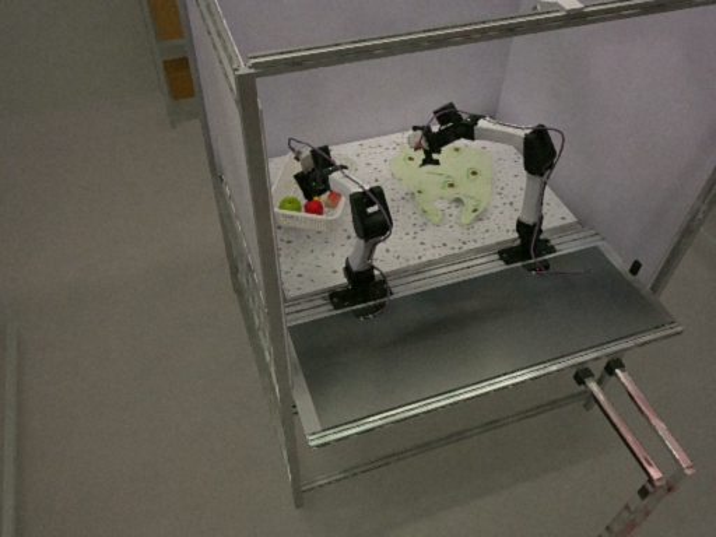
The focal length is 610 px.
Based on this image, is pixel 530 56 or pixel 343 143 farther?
pixel 343 143

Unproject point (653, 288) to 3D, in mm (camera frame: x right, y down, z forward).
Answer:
(966, 66, 2007)

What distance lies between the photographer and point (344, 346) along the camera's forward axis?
5.990 feet

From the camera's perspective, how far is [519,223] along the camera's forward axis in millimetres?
2010

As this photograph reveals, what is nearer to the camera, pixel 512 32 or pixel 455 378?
pixel 512 32

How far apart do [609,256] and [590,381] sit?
1.749 feet

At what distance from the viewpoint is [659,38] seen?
1728 millimetres

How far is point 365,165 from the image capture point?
7.910 ft

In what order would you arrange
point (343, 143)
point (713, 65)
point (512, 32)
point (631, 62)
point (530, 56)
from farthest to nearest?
1. point (343, 143)
2. point (530, 56)
3. point (631, 62)
4. point (713, 65)
5. point (512, 32)

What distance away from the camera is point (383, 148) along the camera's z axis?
2.487m

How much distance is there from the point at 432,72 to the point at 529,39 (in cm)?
37.6

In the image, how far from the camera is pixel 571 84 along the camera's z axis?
2.143 m

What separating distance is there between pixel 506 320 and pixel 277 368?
2.465 feet

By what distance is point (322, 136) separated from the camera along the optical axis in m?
2.455

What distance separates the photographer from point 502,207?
2262 mm

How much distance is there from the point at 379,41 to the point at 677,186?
3.852 ft

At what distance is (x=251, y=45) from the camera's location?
208.7 centimetres

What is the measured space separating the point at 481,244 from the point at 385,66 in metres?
0.776

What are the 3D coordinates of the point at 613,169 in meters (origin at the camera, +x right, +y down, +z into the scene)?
(0.845, -0.326, 2.035)

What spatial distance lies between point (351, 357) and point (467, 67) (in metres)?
1.326

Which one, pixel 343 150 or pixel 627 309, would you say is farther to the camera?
pixel 343 150

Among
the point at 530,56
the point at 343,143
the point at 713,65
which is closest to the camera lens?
the point at 713,65

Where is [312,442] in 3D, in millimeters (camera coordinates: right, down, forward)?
(-119, 456, 1611)
